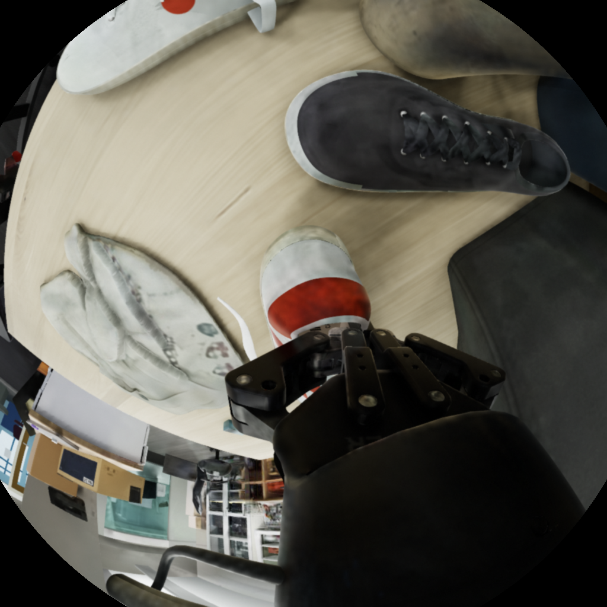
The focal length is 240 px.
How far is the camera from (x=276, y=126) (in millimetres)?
140

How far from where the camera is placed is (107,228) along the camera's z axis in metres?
0.167

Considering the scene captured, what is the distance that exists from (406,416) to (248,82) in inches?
8.21

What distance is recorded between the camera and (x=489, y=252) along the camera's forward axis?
18.8cm

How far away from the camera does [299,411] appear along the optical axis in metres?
0.074

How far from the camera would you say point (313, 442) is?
61 mm

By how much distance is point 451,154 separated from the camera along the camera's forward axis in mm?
106

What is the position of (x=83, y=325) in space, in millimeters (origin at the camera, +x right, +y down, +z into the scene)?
(-271, 27, 210)

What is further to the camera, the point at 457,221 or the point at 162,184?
the point at 457,221

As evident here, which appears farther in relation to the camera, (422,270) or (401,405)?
(422,270)

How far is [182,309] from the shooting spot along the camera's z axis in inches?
8.77

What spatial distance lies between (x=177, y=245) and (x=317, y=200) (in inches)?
5.03

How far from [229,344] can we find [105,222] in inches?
7.42

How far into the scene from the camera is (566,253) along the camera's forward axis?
4.90 inches

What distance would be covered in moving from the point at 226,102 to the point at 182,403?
36.6cm

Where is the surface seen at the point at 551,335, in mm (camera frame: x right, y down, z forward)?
(187, 24, 112)

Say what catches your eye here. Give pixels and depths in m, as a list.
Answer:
- dark grey shoe [376, 136]: 0.116 m
- white shoe [293, 297]: 0.113 m
- light grey cloth [137, 325]: 0.205 m

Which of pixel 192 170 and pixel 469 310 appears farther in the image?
pixel 469 310
